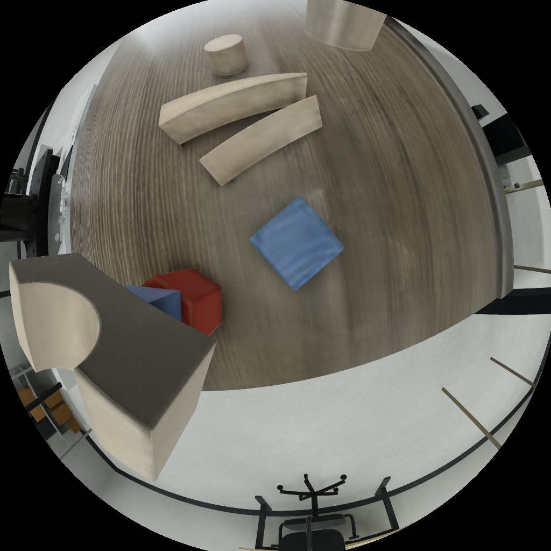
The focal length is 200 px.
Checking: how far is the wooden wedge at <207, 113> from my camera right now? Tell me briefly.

Looks like 8.4 centimeters.

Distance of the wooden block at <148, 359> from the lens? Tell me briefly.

I'd say 2.7 centimeters.

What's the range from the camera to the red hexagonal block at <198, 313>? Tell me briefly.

The red hexagonal block at <198, 313> sits about 8.0 centimeters away.

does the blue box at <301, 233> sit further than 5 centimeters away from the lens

yes

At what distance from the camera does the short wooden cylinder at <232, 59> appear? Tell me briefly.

7.7 centimeters, roughly.

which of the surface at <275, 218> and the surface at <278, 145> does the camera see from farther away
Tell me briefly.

the surface at <278, 145>

